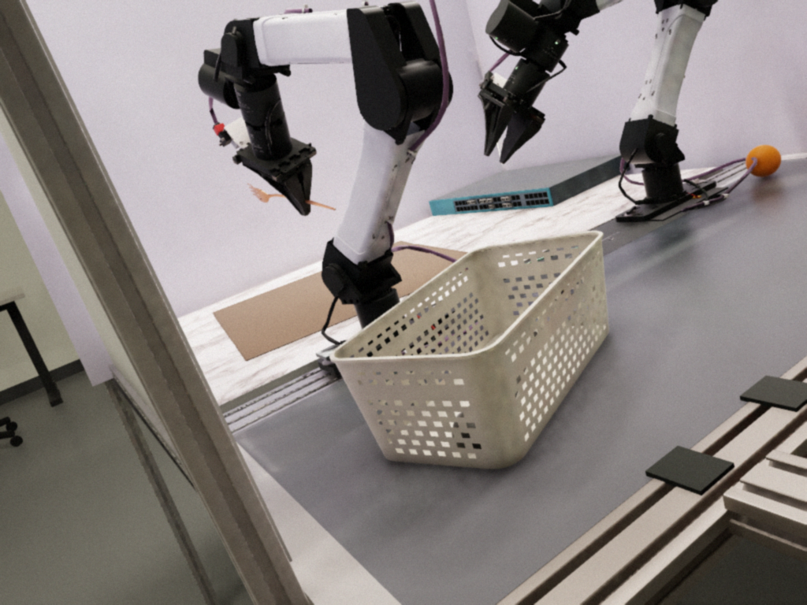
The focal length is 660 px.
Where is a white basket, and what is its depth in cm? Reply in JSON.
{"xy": [492, 383], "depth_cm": 50.3}
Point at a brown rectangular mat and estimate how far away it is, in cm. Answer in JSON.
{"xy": [251, 329], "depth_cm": 121.2}
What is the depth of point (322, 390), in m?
0.825
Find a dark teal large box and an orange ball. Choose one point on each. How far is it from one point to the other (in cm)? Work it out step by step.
Dark teal large box: pixel (543, 181), depth ≈ 154.7 cm
Orange ball: pixel (770, 163), depth ≈ 113.3 cm
Offset across the image ≈ 30.7 cm
Depth offset = 154.7 - 113.3 = 41.4 cm
Total distance = √(offset across the image² + depth offset²) = √(30.7² + 41.4²) = 51.5 cm
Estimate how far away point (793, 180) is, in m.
1.087
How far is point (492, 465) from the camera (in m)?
0.536
